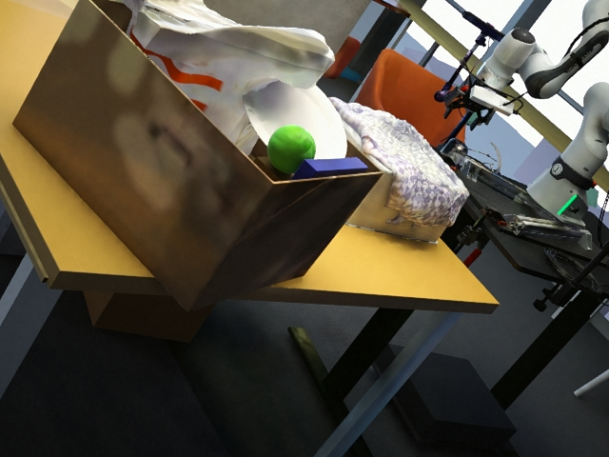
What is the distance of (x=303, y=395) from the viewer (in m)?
2.678

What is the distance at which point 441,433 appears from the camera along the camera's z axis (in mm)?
2821

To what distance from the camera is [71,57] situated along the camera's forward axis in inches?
54.60

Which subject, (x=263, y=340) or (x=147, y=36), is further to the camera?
(x=263, y=340)

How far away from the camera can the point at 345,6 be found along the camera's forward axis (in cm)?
244.8

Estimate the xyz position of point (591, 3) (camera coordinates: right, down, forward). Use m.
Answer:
(0.788, -0.618, 2.301)

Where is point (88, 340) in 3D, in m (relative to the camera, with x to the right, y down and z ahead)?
(-0.589, 0.305, 2.308)

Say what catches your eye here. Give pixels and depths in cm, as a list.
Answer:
- green ball (302, 145): 133.0 cm
- brown cardboard box (75, 109): 138.9 cm
- checked cloth (399, 143): 212.8 cm

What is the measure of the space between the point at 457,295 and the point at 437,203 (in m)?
0.226

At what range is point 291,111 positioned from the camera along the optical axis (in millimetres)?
1506

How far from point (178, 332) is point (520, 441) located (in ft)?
4.998

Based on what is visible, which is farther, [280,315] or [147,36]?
[280,315]

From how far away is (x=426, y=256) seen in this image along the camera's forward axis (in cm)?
210.2

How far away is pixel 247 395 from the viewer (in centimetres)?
251.4

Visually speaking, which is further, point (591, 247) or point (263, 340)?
point (263, 340)

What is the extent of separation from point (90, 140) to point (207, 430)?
1147 millimetres

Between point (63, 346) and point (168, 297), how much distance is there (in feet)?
1.060

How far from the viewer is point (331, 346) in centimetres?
302.9
